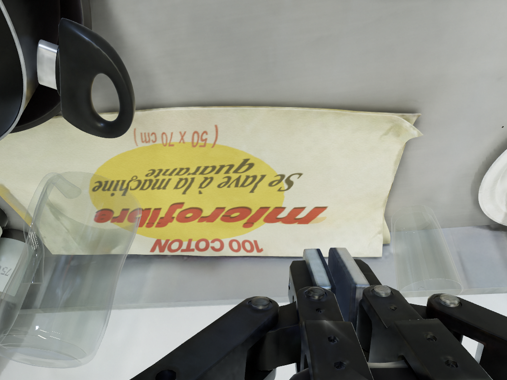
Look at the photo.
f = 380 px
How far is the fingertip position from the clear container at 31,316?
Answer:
33.9 cm.
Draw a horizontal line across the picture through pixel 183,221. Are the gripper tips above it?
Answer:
No.
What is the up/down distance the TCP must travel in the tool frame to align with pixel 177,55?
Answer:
Up by 10.3 cm.
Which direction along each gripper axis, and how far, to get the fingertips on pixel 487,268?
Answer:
Right by 28.8 cm, then down by 15.2 cm, then forward by 31.0 cm.
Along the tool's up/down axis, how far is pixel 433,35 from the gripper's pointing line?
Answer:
Up by 11.7 cm.
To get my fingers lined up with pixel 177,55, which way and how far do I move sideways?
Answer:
Left by 9.6 cm.
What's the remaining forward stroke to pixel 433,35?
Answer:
21.4 cm.
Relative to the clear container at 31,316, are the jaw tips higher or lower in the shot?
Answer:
Higher.
